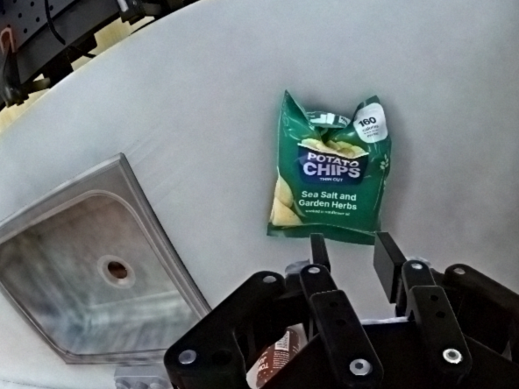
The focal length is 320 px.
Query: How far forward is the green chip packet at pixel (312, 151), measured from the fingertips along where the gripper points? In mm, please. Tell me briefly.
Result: It's 112 mm.
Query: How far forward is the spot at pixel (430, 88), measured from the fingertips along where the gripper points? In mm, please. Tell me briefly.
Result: It's 148 mm.
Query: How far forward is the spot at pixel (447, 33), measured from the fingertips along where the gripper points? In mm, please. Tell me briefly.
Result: It's 139 mm.
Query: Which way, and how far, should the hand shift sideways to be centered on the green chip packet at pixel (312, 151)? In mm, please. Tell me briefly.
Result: Around 16 mm to the left.
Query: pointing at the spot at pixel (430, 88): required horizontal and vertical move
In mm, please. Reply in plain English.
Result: 102 mm to the right and 102 mm up in the gripper's frame.
